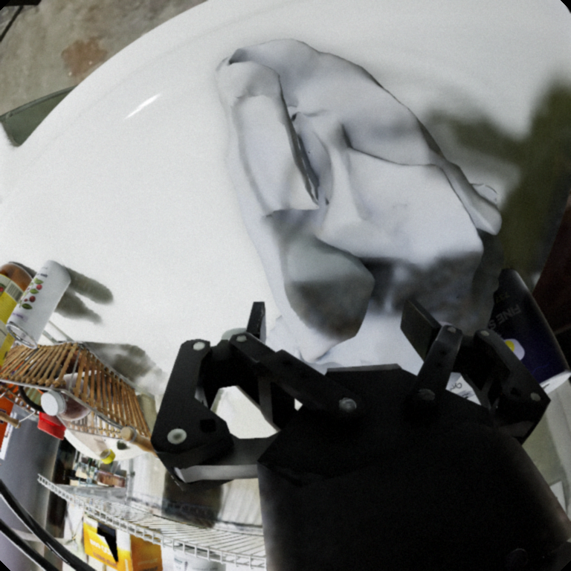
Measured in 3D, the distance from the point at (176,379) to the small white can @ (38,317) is 0.226 m.
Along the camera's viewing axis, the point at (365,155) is 0.137 m out.
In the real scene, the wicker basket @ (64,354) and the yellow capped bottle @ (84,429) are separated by 0.192 m, point to point.
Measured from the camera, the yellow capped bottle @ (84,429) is 0.370 m away.
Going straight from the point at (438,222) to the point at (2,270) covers 0.431 m.
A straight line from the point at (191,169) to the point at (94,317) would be 0.255 m long.
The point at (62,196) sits 0.169 m from the camera.
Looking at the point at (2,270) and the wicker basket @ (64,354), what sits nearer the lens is the point at (2,270).
